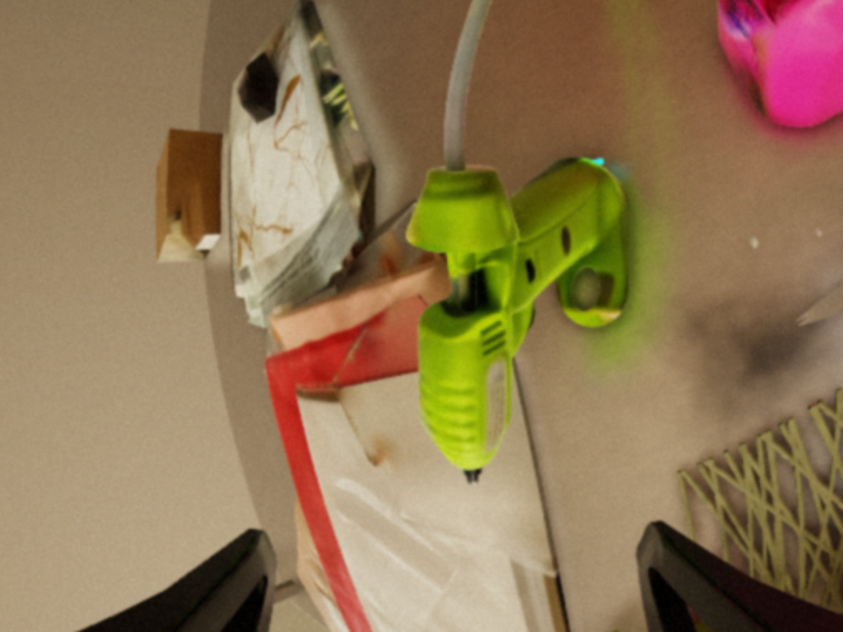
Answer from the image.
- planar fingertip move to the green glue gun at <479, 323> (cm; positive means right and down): [1, -3]
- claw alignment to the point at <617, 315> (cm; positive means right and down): [10, -1]
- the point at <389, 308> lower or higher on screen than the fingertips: higher
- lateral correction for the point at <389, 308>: left
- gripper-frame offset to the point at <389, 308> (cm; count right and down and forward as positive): [-5, 3, 28]
